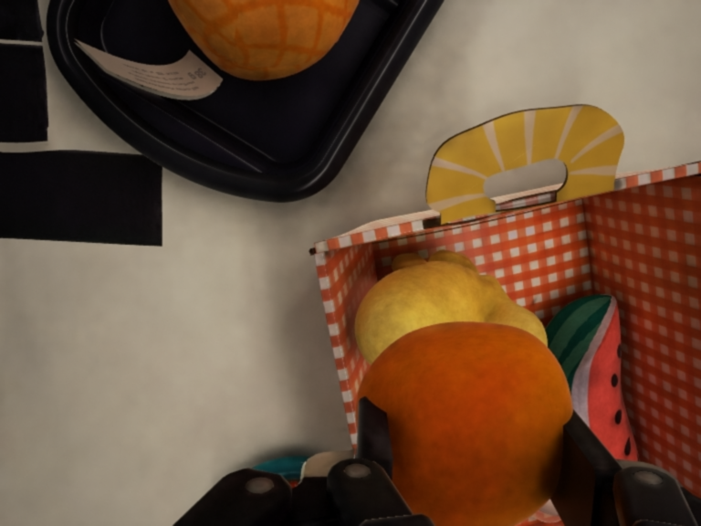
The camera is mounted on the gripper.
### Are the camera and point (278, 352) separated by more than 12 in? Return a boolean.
true

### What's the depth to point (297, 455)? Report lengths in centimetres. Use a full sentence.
The camera sees point (297, 455) at a depth of 39.3 cm.

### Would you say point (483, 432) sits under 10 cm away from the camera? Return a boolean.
false

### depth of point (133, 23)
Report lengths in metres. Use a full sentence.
The camera sees point (133, 23) at a depth of 0.317 m.

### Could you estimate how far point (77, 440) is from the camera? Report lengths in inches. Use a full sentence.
Point (77, 440) is at a depth of 14.9 in.

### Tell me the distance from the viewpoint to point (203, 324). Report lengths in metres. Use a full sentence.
The z-distance from the camera to point (203, 324) is 0.365 m.

